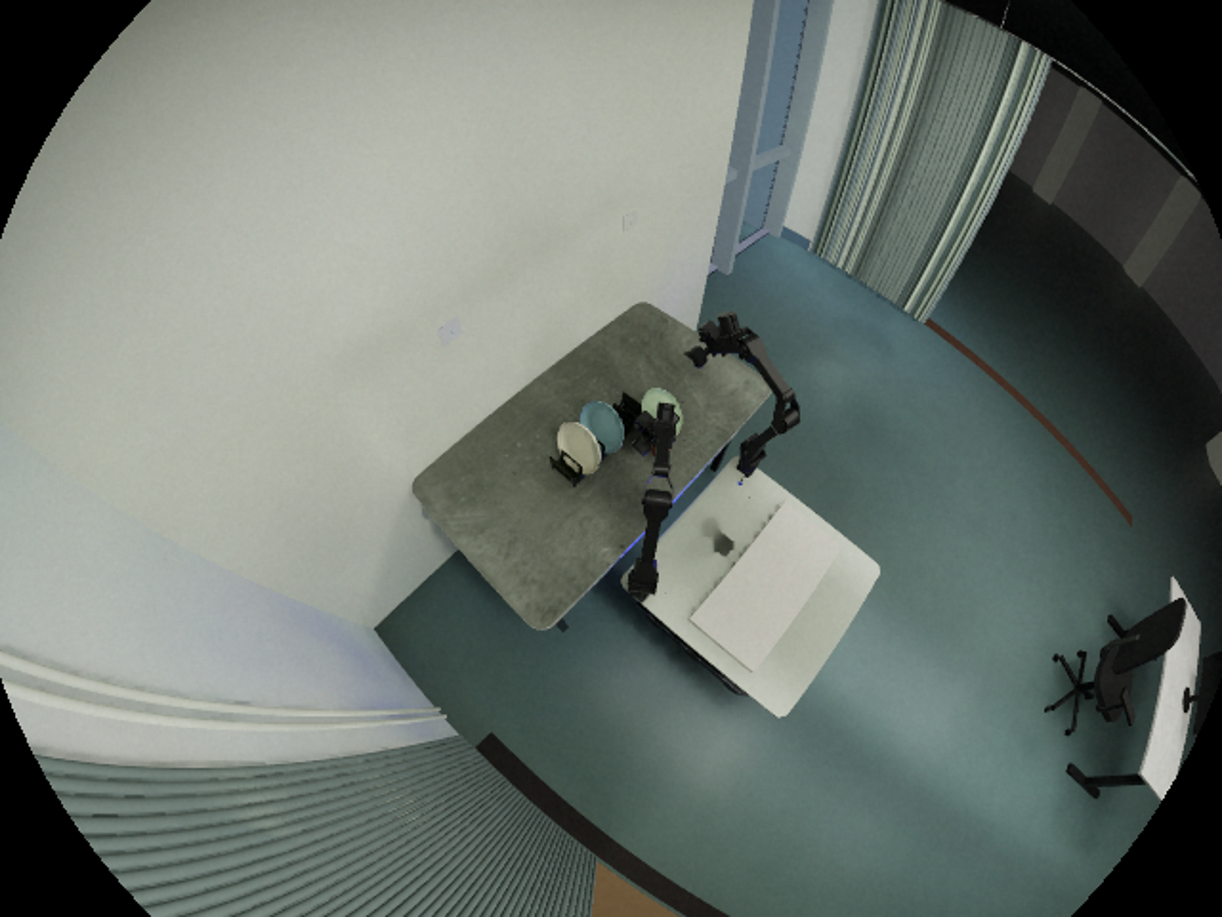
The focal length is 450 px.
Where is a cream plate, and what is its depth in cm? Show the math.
Position in the image: (569, 436)
Edge pixels: (566, 422), (591, 473)
Apparent size = sqrt((591 - 566)^2 + (473 - 422)^2) = 57 px
True size ≈ 20.1 cm
Depth = focal length * true size / apparent size = 450 * 20.1 / 57 = 158.7 cm
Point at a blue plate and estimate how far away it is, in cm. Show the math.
Position in the image: (598, 411)
Edge pixels: (586, 403), (622, 444)
Apparent size = sqrt((622 - 586)^2 + (444 - 403)^2) = 55 px
True size ≈ 19.9 cm
Depth = focal length * true size / apparent size = 450 * 19.9 / 55 = 162.8 cm
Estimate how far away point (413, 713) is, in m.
1.55
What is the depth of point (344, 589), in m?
1.63
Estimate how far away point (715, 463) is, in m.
2.40
